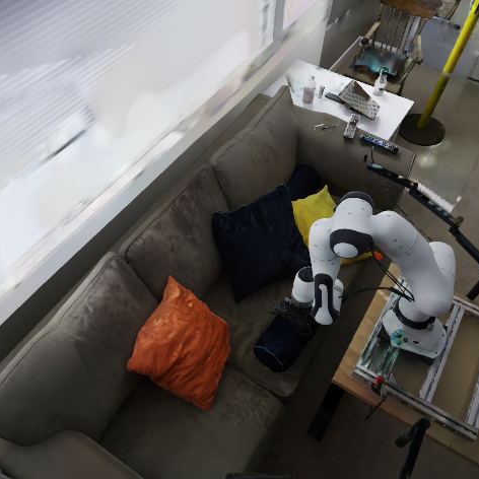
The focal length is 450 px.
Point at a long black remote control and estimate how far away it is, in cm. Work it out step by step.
Location: (395, 151)
Opposite edges: (360, 135), (398, 152)
Size in pixels = √((398 − 360)² + (152 − 135)²) = 42 px
True size ≈ 21.1 cm
Distance from the camera = focal length × true size / size in pixels = 450 × 21.1 / 42 = 226.1 cm
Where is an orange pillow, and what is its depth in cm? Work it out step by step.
Location: (183, 325)
Opposite edges: (164, 388), (207, 306)
Size in pixels = √((207 − 164)² + (388 − 306)²) = 93 px
True size ≈ 36.0 cm
Distance from the camera = focal length × true size / size in pixels = 450 × 36.0 / 93 = 174.2 cm
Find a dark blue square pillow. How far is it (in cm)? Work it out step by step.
Location: (276, 247)
Opposite edges: (220, 257), (299, 230)
Size in pixels = √((299 − 220)² + (257 − 230)²) = 83 px
True size ≈ 38.5 cm
Distance from the camera = focal length × true size / size in pixels = 450 × 38.5 / 83 = 208.7 cm
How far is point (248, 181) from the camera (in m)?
2.146
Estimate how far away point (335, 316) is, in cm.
156.7
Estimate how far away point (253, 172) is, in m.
2.154
